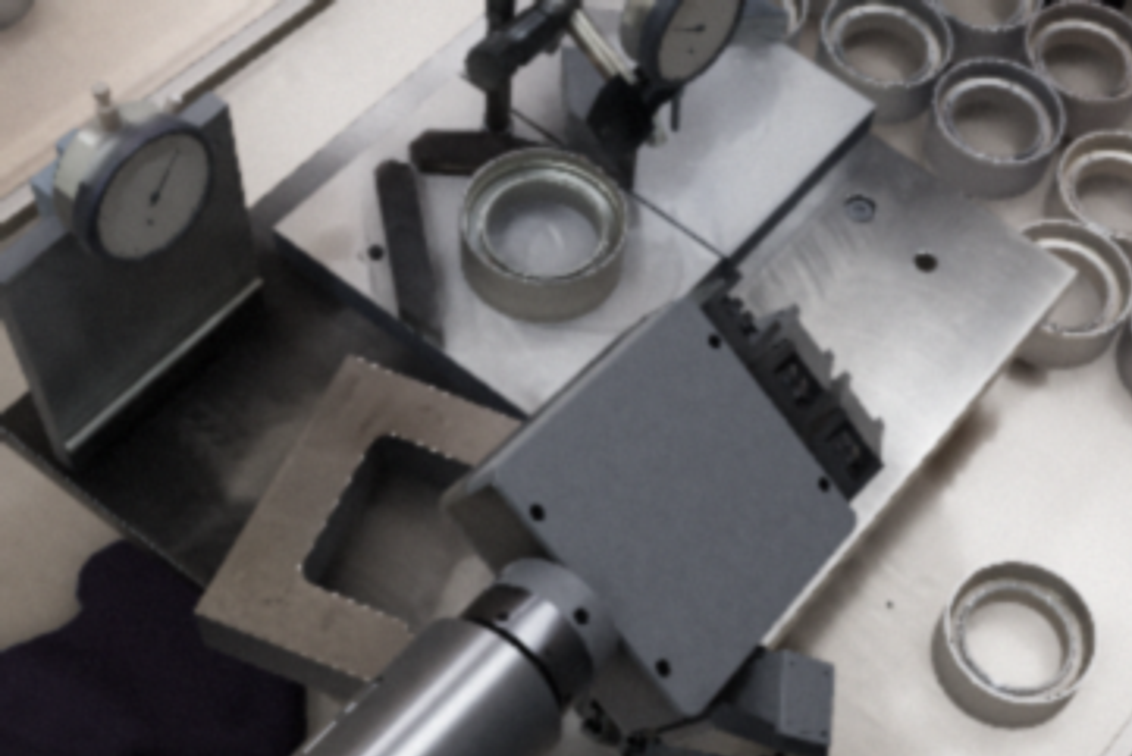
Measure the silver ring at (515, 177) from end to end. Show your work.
True size ~ 7.7 cm
Edges: (542, 148), (542, 323)
Size in pixels = 323 - 148 = 175 px
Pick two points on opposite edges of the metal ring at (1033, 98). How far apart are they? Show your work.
True size ~ 7.0 cm
Edges: (931, 108), (1056, 150)
Size in pixels = sqrt((1056 - 931)**2 + (150 - 108)**2) = 132 px
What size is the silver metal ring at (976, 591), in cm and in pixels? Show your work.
True size ~ 7.7 cm
Edges: (977, 720), (1053, 568)
Size in pixels = sqrt((1053 - 977)**2 + (720 - 568)**2) = 170 px
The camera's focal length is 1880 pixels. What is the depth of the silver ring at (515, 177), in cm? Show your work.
Depth = focal length * true size / size in pixels = 1880 * 7.7 / 175 = 82.7 cm
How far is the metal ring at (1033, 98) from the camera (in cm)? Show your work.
Depth = focal length * true size / size in pixels = 1880 * 7.0 / 132 = 99.7 cm
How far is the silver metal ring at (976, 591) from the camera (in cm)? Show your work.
Depth = focal length * true size / size in pixels = 1880 * 7.7 / 170 = 85.2 cm
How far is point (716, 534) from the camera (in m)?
0.576
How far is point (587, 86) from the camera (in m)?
0.827
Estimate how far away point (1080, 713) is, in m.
0.854
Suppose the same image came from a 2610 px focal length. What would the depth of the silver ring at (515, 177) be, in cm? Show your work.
Depth = focal length * true size / size in pixels = 2610 * 7.7 / 175 = 114.8 cm
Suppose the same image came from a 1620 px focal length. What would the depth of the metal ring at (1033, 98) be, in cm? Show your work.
Depth = focal length * true size / size in pixels = 1620 * 7.0 / 132 = 85.9 cm
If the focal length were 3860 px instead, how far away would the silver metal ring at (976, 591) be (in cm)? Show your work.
Depth = focal length * true size / size in pixels = 3860 * 7.7 / 170 = 174.8 cm
